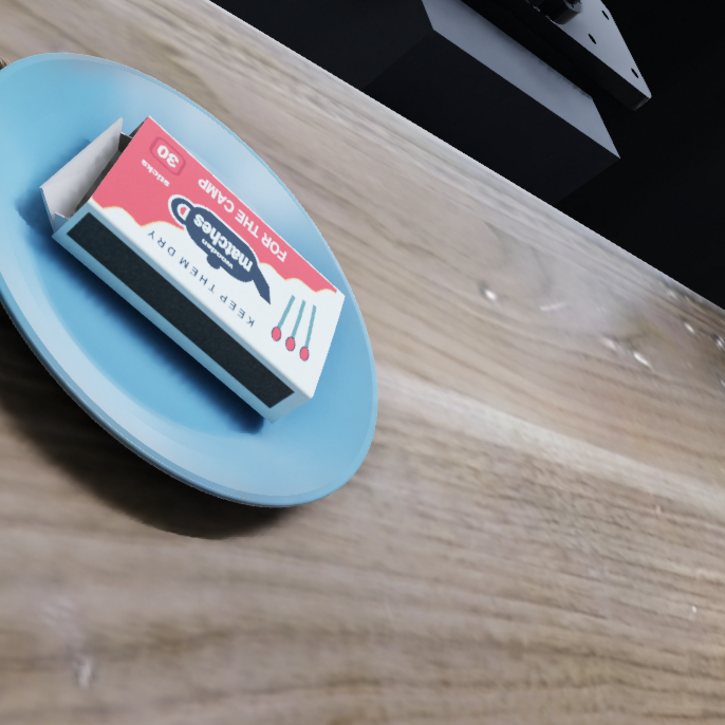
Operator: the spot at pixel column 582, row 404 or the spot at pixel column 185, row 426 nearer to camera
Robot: The spot at pixel column 185, row 426
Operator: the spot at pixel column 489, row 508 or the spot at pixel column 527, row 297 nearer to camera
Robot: The spot at pixel column 489, row 508
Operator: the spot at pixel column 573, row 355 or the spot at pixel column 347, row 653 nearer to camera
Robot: The spot at pixel column 347, row 653
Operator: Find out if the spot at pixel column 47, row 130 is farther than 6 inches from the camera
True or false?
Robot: True
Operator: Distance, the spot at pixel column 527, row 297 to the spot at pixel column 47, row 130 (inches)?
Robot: 7.4 inches
